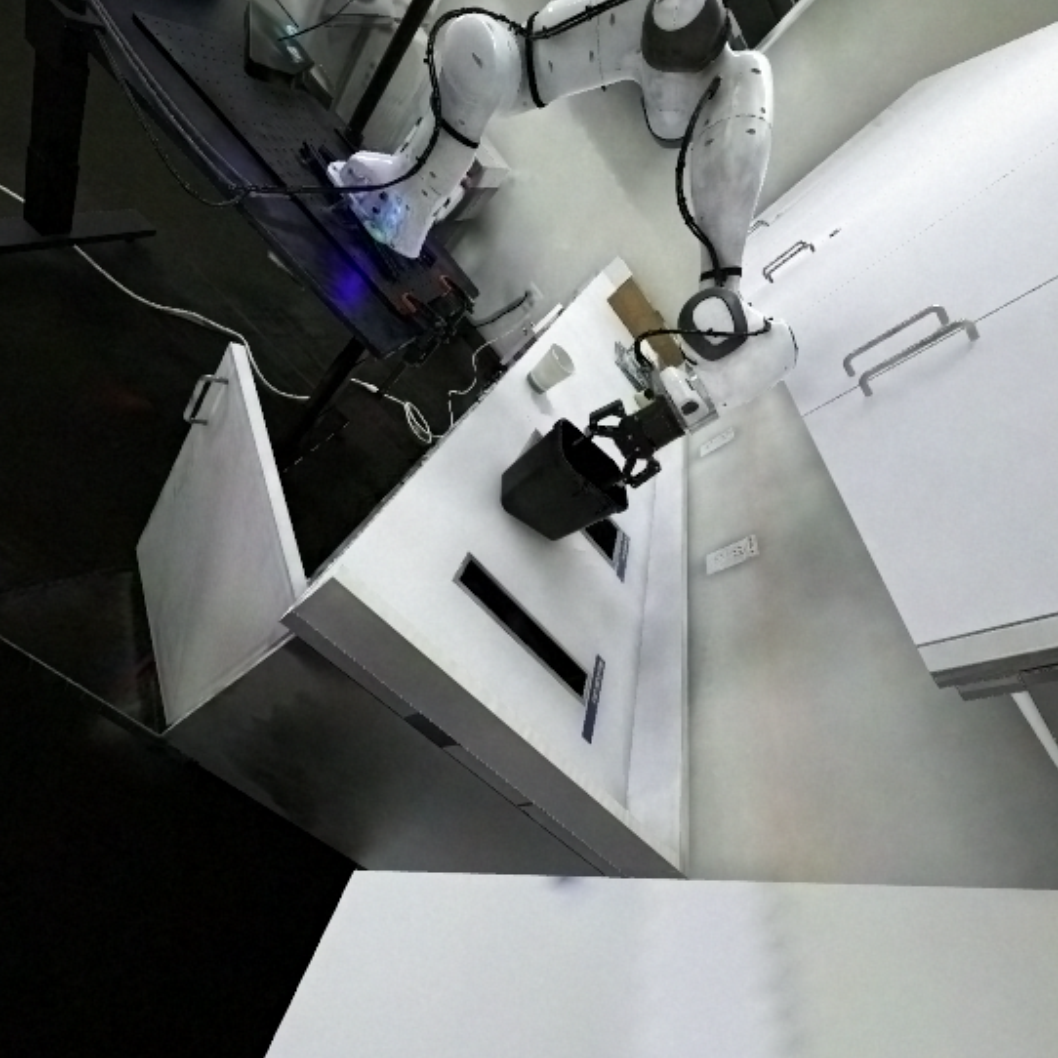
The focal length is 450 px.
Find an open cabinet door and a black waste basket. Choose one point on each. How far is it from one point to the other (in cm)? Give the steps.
Open cabinet door: pixel (205, 506), depth ≈ 73.4 cm
Black waste basket: pixel (553, 471), depth ≈ 75.2 cm
Gap across the image ≈ 56.8 cm
Depth gap = 75.2 - 73.4 = 1.8 cm
Total distance = √(gap across the image² + depth gap²) = √(56.8² + 1.8²) = 56.8 cm
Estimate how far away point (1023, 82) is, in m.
0.943
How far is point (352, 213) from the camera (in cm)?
93.2
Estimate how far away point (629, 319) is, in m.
2.148
